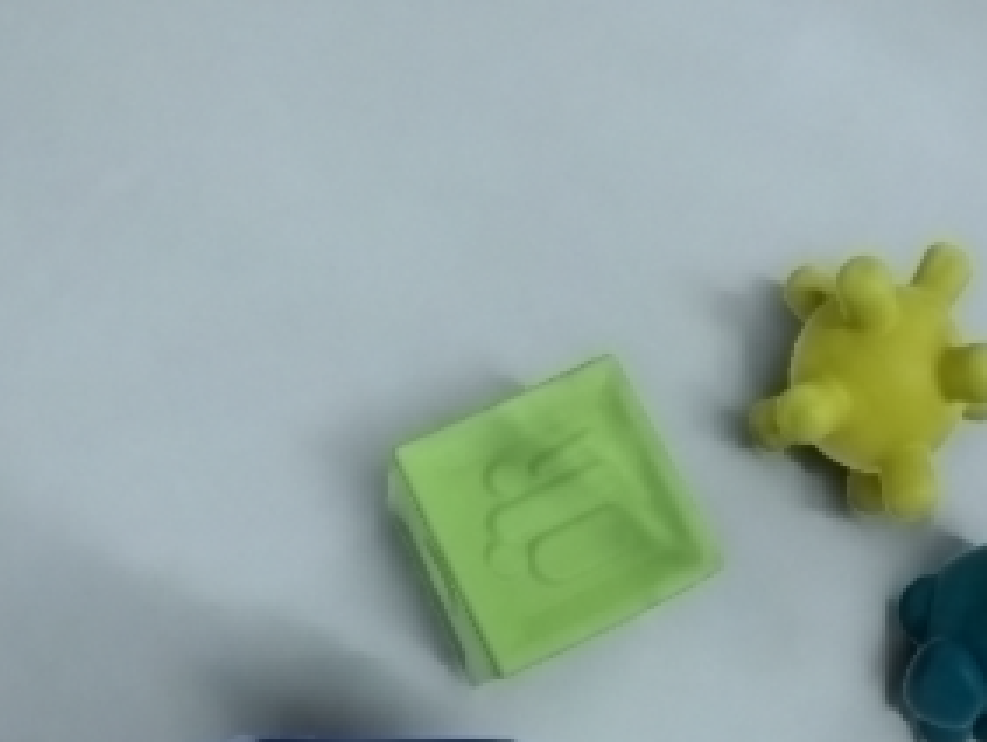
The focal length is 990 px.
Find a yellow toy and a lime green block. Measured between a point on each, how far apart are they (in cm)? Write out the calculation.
Yellow toy: at (897, 351), depth: about 21.7 cm
Lime green block: at (575, 509), depth: about 20.0 cm
Gap across the image: about 9.1 cm
Depth gap = 21.7 - 20.0 = 1.7 cm
Total distance = sqrt(gap across the image^2 + depth gap^2) = sqrt(9.1^2 + 1.7^2) = 9.3 cm
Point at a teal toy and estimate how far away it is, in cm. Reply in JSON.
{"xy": [974, 642], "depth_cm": 20.3}
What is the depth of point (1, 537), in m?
0.249
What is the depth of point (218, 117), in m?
0.304
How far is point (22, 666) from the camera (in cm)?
23.5
